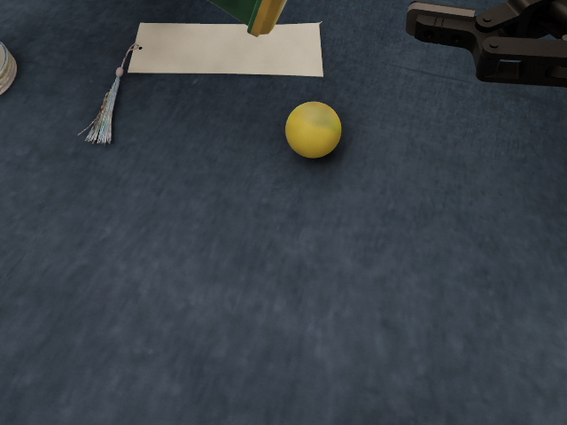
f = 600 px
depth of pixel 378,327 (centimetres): 47.2
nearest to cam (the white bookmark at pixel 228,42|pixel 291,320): pixel 291,320
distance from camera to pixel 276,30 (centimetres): 62.1
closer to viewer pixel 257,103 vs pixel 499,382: pixel 499,382
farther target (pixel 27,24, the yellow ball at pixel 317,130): pixel 27,24
